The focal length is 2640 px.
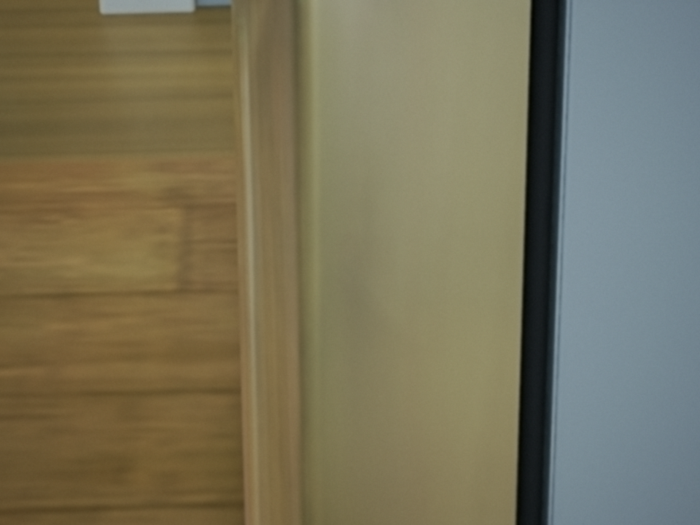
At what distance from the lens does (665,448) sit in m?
0.968

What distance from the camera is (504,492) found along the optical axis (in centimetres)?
96.5

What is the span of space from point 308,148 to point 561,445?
0.154 metres

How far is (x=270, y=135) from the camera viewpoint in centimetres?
101.5

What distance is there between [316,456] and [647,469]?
12.3 centimetres

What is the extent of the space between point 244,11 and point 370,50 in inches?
9.51

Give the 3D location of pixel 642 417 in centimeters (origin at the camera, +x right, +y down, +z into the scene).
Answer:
(10.7, 5.7, 96.2)

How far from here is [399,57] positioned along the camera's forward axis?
2.905 ft

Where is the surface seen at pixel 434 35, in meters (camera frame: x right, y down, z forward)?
(0.028, -0.076, 0.882)

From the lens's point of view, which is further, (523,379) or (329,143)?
(523,379)

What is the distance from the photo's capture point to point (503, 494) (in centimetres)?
96.6

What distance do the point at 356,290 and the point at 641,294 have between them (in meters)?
0.102

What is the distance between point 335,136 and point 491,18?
67mm

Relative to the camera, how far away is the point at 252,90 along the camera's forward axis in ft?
3.586

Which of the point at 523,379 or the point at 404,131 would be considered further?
the point at 523,379

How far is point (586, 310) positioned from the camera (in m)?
0.941

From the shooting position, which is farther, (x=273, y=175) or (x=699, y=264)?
(x=273, y=175)

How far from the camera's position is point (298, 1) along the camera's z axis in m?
0.878

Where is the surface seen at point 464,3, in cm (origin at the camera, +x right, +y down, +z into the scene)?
(3.8, -8.6, 87.7)

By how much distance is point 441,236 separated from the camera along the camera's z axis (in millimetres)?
917

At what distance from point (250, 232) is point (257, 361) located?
57 mm
